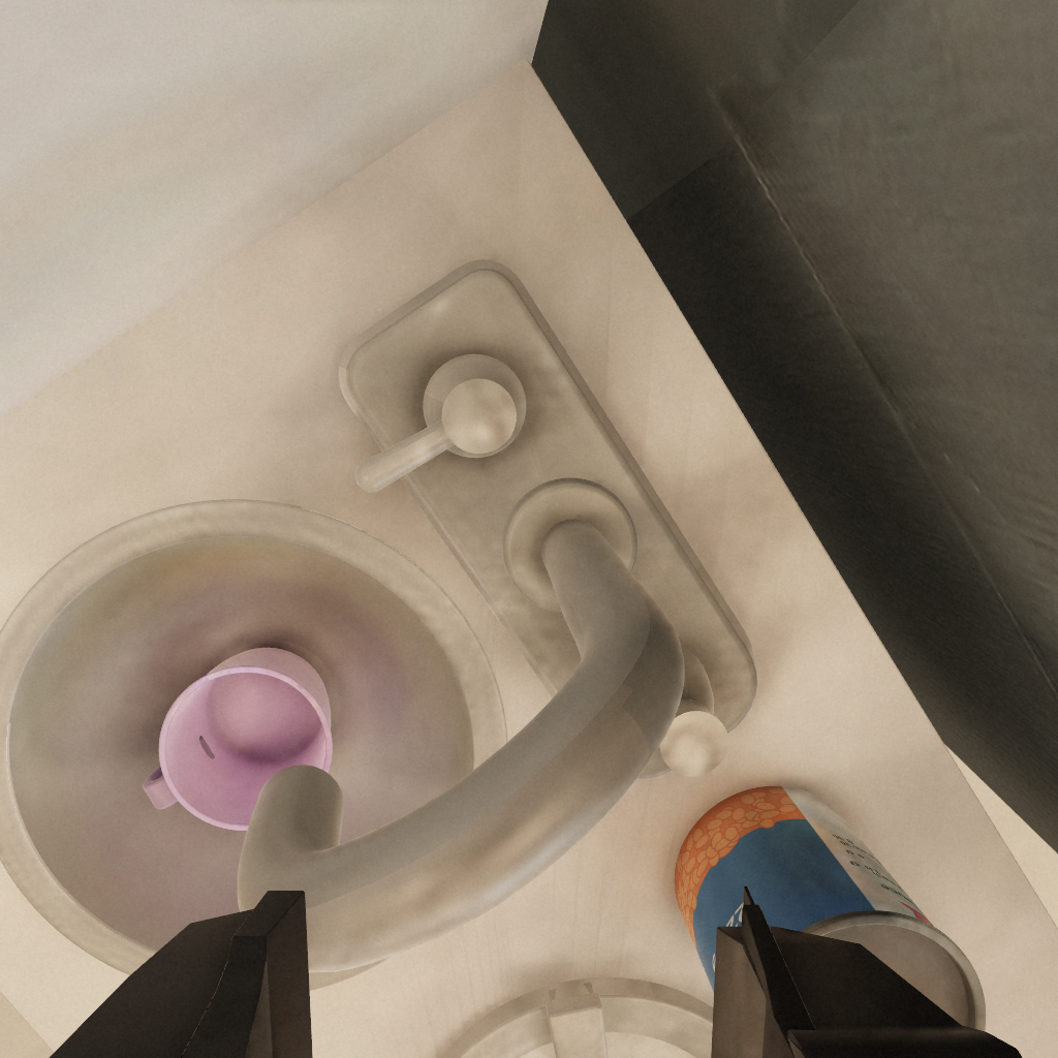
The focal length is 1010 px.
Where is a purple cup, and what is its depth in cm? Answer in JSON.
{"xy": [227, 716], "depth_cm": 36.3}
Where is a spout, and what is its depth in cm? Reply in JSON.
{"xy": [450, 885], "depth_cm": 15.0}
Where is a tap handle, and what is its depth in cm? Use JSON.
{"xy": [487, 401], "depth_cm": 23.8}
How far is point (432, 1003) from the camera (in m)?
0.333
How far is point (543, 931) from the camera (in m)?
0.332
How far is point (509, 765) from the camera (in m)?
0.157
